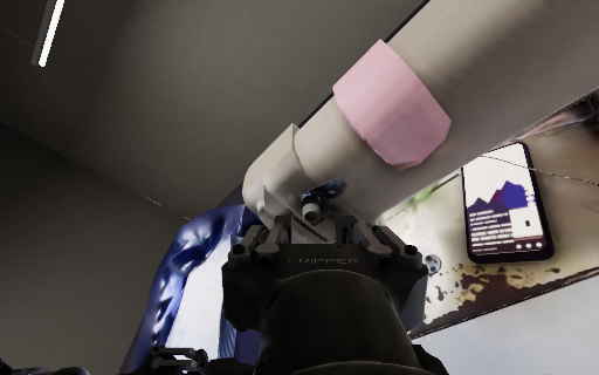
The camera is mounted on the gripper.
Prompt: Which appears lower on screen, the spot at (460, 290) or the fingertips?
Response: The spot at (460, 290) is lower in the 2D image.

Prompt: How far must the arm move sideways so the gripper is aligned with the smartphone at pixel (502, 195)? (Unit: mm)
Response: Around 236 millimeters to the right.

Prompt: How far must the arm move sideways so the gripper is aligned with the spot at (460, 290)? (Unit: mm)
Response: Around 177 millimeters to the right.

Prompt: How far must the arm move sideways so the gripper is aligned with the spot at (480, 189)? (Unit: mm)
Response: Around 226 millimeters to the right.

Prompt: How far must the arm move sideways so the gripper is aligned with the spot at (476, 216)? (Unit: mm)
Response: Around 211 millimeters to the right.

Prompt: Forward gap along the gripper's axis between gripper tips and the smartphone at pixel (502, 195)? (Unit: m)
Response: The smartphone at pixel (502, 195): 0.091 meters.

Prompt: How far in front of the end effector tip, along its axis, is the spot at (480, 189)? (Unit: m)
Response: About 0.117 meters along the axis.

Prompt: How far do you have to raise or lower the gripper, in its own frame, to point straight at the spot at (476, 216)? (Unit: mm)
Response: Move 33 millimeters down.

